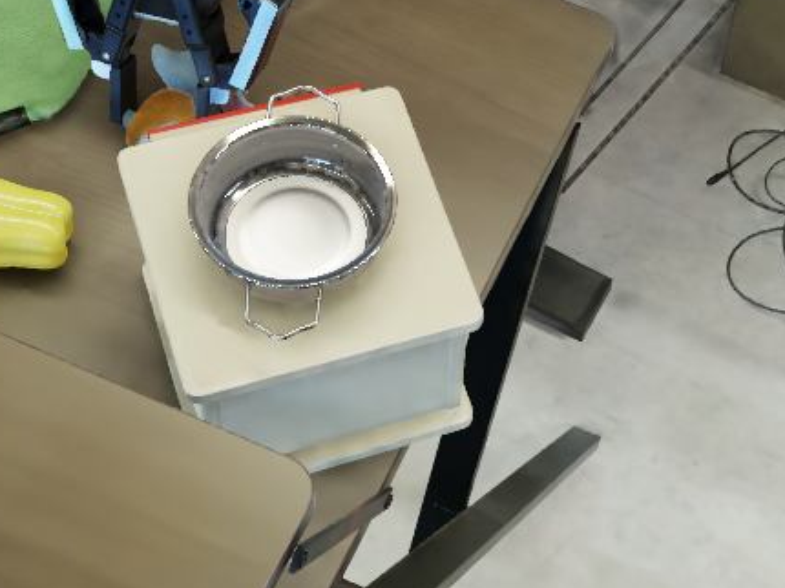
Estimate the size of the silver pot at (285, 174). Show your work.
True size ≈ 9.8 cm
Edges: (226, 135), (352, 282)
Apparent size = √((352 − 226)² + (282 − 135)²) = 194 px
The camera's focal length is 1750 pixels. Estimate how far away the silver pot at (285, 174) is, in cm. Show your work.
Depth = focal length × true size / apparent size = 1750 × 9.8 / 194 = 88.4 cm
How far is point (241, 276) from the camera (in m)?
0.819
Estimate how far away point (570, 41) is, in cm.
107.9
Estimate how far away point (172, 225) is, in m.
0.866
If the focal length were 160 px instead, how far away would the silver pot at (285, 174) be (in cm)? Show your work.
Depth = focal length × true size / apparent size = 160 × 9.8 / 194 = 8.1 cm
